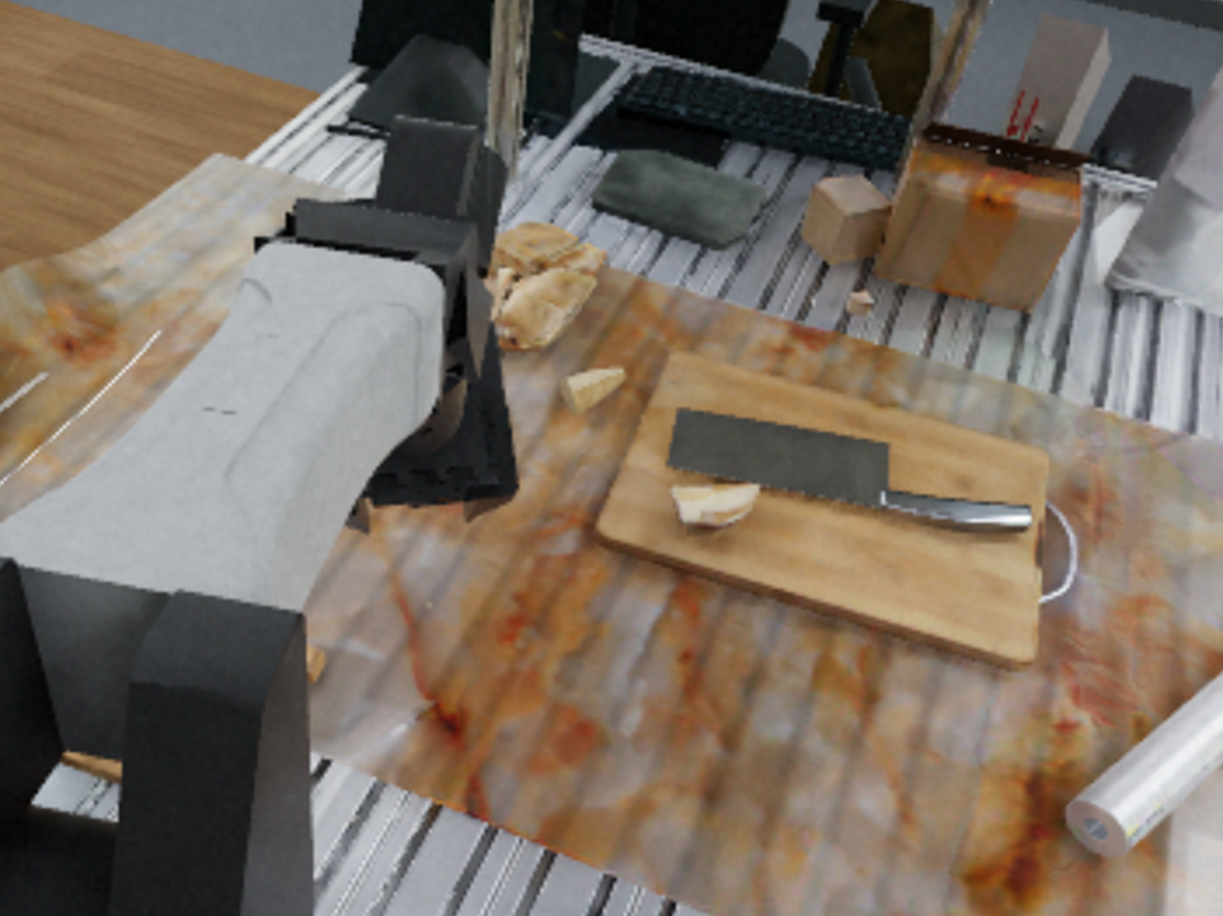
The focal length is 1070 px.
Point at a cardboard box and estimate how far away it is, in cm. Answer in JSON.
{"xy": [966, 196], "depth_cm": 99.3}
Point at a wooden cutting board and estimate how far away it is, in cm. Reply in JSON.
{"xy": [841, 565], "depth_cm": 82.0}
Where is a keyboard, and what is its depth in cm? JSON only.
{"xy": [869, 144], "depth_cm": 121.2}
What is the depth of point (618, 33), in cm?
160.6
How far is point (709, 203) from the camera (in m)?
1.128
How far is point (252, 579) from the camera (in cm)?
22.4
